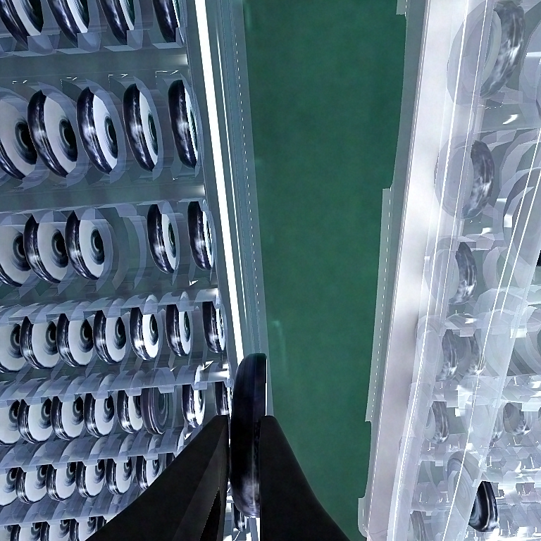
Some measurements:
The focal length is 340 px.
Question: What's the distance to the surface at [103, 133] from the camera position?
Answer: 15.6 cm

Question: Depth-wise, which is further back, the surface at [368, 298] or the surface at [239, 466]?
Answer: The surface at [368, 298]

Question: From this vantage point, how far off is the surface at [53, 478]?
Answer: 22.5 cm

Question: Quick one: depth of the surface at [370, 248]?
Answer: 21.9 cm

Question: closer one? the surface at [288, 384] / the surface at [68, 411]
Answer: The surface at [68, 411]

Question: How far do you reckon the surface at [288, 384] is from the surface at [239, 466]?
Answer: 18.6 cm

